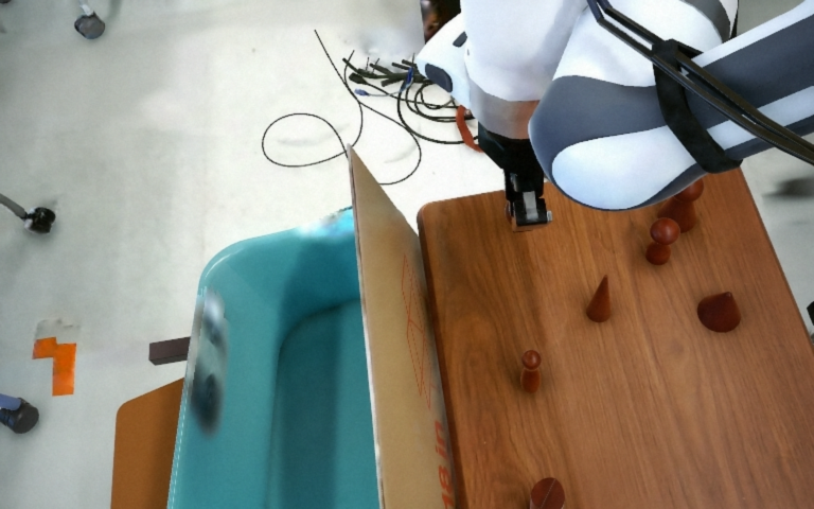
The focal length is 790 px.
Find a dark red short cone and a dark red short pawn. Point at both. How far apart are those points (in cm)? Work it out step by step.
Dark red short cone: at (710, 314), depth ≈ 74.7 cm
Dark red short pawn: at (660, 241), depth ≈ 75.2 cm
Offset across the image ≈ 8.2 cm
Depth offset = 75.2 - 74.7 = 0.5 cm
Total distance = sqrt(offset across the image^2 + depth offset^2) = sqrt(8.2^2 + 0.5^2) = 8.2 cm
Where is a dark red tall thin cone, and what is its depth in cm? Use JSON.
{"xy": [597, 306], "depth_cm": 75.3}
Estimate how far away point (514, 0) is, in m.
0.492
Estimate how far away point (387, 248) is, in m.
0.744
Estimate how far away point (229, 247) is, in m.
0.838
